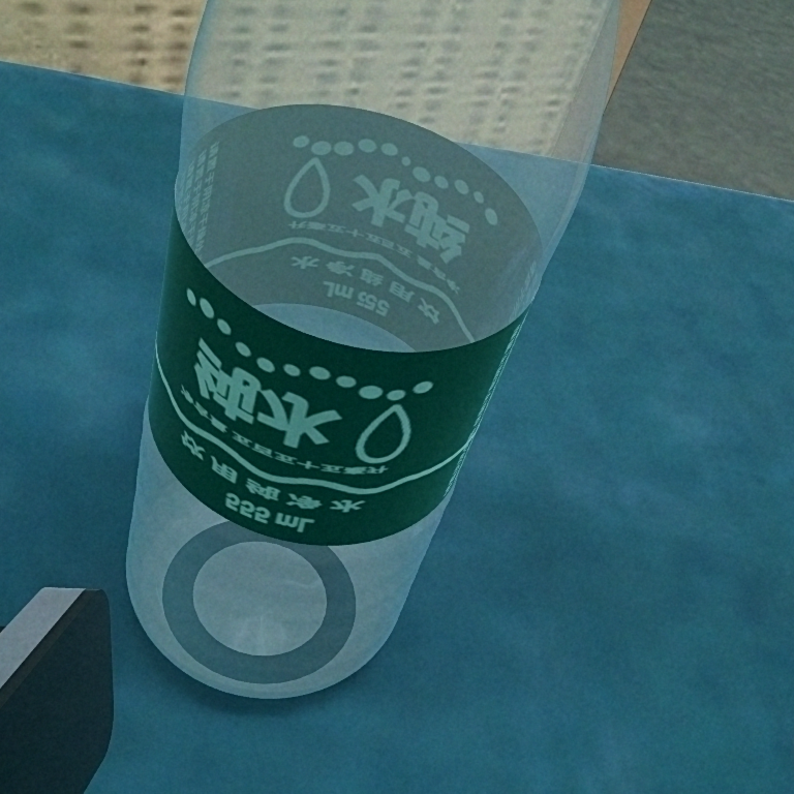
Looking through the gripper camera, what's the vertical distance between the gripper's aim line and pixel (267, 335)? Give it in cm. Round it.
Offset is 3 cm up.
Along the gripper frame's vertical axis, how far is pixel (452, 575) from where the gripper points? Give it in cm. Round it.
In the tool frame, the vertical correction needed to align with pixel (452, 575) is 5 cm down.
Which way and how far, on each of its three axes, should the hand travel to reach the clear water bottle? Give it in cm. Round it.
Estimate: 2 cm to the left, 3 cm up and 4 cm forward.
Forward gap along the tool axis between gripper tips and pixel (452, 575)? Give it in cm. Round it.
14 cm more.
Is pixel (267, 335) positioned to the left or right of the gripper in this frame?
Left, judging by the image.
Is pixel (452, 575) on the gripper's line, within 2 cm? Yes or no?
No.
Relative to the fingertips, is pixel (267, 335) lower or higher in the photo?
Pixel (267, 335) is higher in the photo.
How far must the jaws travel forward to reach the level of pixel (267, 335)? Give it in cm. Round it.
Pixel (267, 335): 4 cm.
